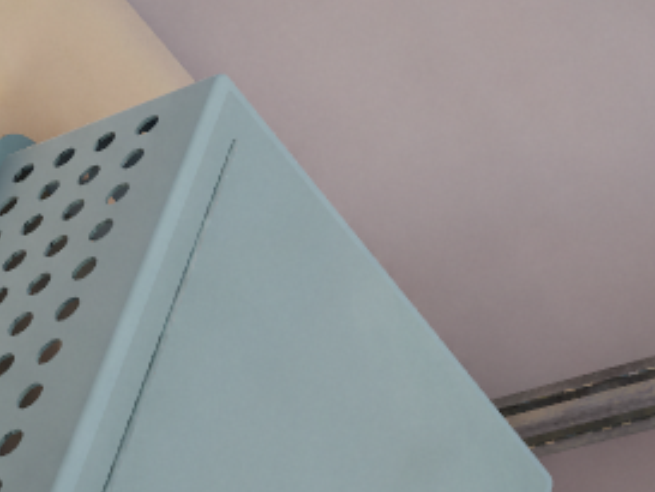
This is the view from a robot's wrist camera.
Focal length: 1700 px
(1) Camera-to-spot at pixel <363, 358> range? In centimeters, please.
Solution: 49.4 centimetres.
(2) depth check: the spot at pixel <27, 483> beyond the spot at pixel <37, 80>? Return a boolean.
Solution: False
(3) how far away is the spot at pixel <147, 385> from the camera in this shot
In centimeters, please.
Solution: 40.6 centimetres.
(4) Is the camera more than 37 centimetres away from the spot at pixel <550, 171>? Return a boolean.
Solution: True
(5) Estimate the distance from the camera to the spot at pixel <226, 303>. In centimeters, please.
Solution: 44.5 centimetres.
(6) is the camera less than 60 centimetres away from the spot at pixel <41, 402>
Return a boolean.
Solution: True
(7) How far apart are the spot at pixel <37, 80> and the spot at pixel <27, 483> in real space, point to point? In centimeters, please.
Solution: 19.9 centimetres.
